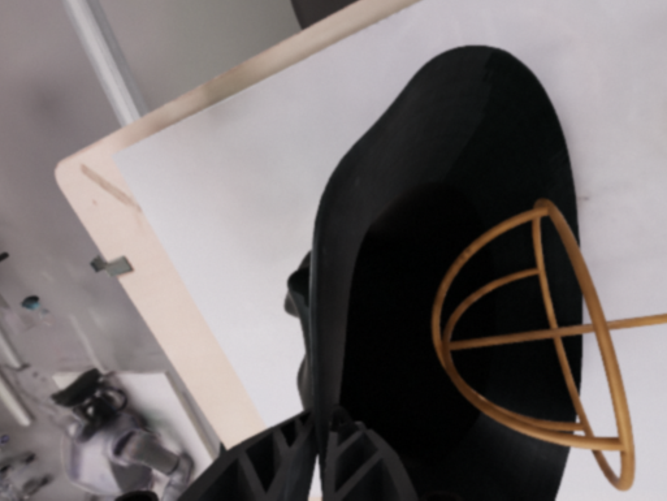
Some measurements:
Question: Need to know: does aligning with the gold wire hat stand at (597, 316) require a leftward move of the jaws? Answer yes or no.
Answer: No.

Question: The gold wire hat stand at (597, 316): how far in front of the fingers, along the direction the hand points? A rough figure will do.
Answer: About 4 cm.

